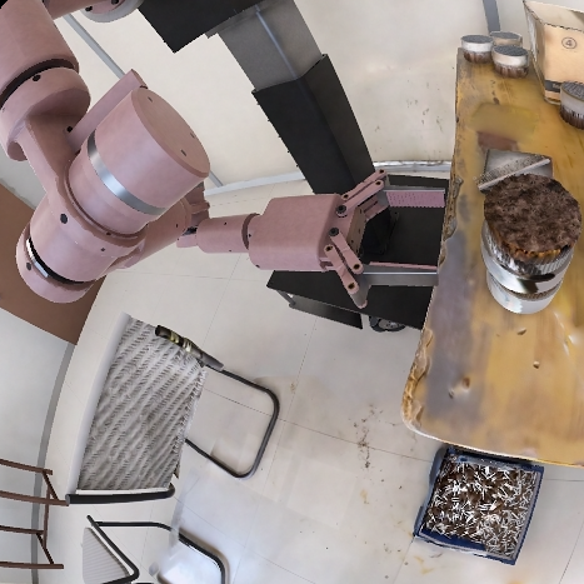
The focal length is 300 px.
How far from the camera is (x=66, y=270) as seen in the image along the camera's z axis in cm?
13.8

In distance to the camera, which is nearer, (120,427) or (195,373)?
(120,427)

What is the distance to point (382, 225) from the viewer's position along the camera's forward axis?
0.864 m

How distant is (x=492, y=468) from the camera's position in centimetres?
62.2

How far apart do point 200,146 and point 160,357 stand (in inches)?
23.26

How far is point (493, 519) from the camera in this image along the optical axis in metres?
0.540

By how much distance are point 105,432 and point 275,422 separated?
0.737m

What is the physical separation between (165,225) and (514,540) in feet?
3.694

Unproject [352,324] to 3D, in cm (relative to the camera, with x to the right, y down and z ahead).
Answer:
(20.7, 11.2, 100.6)

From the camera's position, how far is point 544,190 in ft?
0.531

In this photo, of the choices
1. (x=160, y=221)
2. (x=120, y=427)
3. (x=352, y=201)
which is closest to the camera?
(x=160, y=221)

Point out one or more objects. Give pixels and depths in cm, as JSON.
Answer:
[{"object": "chair", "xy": [155, 387], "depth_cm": 63.5}, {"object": "brown cardboard box", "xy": [545, 63], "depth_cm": 25.7}]

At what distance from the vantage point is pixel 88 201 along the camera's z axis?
11.9cm

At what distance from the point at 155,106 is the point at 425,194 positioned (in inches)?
9.21

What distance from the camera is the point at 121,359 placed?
21.49 inches

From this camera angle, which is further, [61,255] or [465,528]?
[465,528]

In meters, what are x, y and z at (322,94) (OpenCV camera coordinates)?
(0.053, -0.399, 0.506)

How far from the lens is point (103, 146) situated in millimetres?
107
